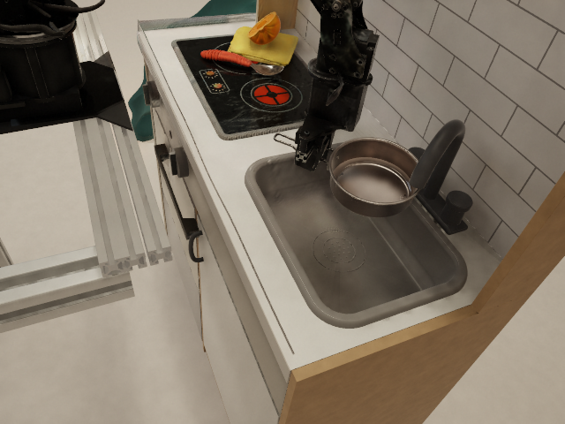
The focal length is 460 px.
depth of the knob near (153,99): 741 mm
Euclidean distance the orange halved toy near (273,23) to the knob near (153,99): 225 mm
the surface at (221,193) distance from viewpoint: 531 mm
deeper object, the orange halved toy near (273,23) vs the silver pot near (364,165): the orange halved toy
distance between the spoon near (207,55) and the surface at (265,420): 527 mm
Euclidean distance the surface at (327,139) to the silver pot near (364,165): 79 mm
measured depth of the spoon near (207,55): 721 mm
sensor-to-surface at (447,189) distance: 561 mm
